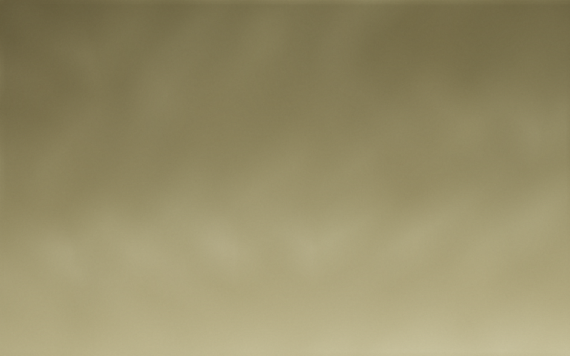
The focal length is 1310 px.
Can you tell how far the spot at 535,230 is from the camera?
7.9 ft

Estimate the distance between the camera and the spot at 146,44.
7.0 ft

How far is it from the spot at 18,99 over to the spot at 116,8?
0.8 ft

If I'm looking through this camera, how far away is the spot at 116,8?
6.8 ft

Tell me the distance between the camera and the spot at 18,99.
7.2 ft

